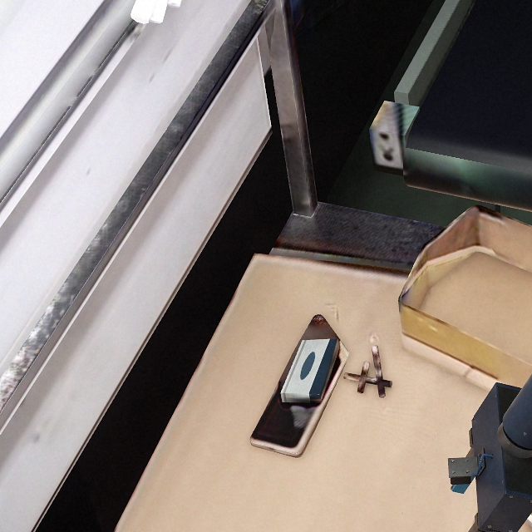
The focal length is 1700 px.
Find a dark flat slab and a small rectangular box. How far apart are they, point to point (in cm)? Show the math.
Dark flat slab: pixel (285, 421), depth ≈ 229.8 cm
Small rectangular box: pixel (307, 378), depth ≈ 232.2 cm
Difference across the image ≈ 6.3 cm
Depth difference = 232.2 - 229.8 = 2.4 cm
Straight-line distance = √(difference across the image² + depth difference²) = √(6.3² + 2.4²) = 6.7 cm
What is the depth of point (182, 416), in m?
2.326
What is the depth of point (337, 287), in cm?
247.9
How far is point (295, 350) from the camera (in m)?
2.386
